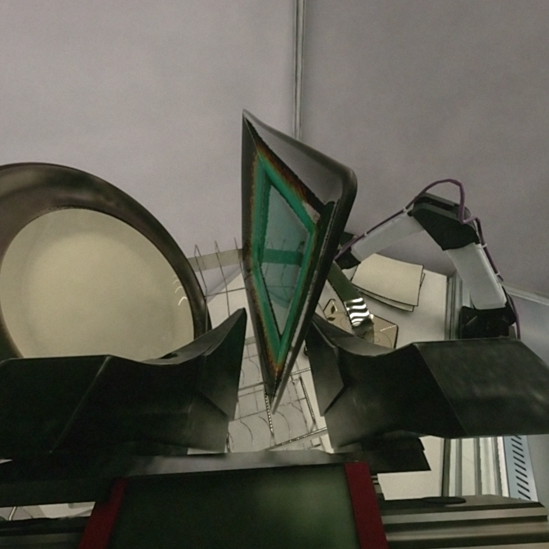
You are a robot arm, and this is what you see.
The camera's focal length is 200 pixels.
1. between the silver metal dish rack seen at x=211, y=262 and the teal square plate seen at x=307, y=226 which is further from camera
The silver metal dish rack.
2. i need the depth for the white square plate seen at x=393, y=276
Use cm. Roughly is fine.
Approx. 73 cm.
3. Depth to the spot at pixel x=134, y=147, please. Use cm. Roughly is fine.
Approx. 40 cm.
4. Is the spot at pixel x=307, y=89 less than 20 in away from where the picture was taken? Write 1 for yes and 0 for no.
0
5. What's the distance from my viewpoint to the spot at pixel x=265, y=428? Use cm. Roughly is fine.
Approx. 45 cm.
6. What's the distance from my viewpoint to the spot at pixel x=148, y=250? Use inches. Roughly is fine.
Approx. 9 in.
